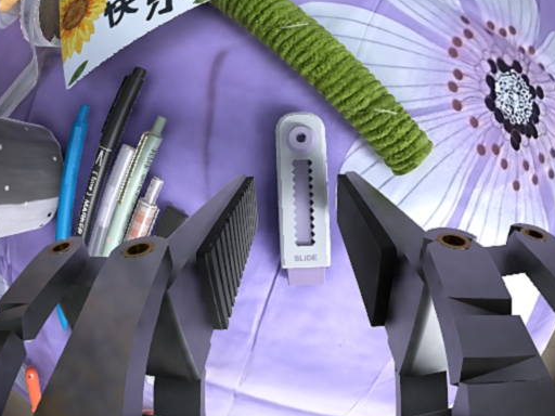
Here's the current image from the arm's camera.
the black marker pen seen at <108, 130> camera distance: 128 millimeters
the orange cylinder seen at <34, 376> depth: 152 millimeters
lens-to-spot at pixel <352, 351> distance: 138 millimeters
camera-to-blue pen seen at <75, 160> distance: 135 millimeters
estimated depth of the knitted sunflower seen at <112, 15>: 106 millimeters
nearer to lens (the spot at pixel <410, 186> / the spot at pixel <89, 342>): The spot at pixel <89, 342>
